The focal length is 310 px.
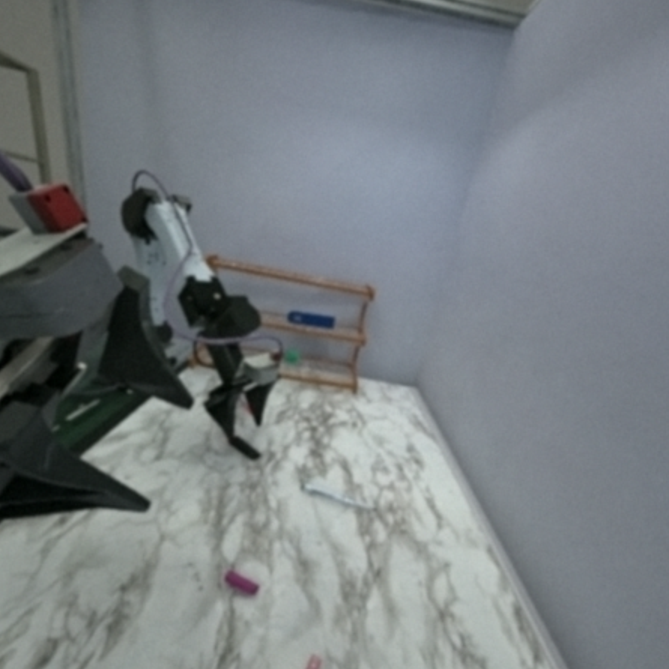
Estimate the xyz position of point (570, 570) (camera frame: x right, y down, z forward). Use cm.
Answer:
(30.1, 30.3, 36.3)

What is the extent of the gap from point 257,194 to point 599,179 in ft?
2.720

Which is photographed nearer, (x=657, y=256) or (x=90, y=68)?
(x=657, y=256)

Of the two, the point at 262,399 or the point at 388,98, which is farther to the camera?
the point at 388,98

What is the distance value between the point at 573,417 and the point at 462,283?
524mm

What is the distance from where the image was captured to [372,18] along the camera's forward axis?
0.901 meters

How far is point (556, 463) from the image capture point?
16.66 inches

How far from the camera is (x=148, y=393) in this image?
25.8 centimetres

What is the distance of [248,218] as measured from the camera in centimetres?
100.4

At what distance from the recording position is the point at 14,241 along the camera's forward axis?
0.439ft

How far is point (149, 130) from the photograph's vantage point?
971 millimetres

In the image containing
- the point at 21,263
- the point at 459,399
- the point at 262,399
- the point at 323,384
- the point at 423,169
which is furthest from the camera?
the point at 423,169

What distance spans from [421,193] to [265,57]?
56.7 centimetres

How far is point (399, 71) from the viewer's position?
0.918m

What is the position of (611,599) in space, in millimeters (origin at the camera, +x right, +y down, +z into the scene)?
(305, 293, 310)

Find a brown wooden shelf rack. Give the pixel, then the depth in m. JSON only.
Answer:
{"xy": [310, 372], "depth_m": 0.952}

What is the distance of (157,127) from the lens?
969mm

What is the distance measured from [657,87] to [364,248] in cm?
66.9
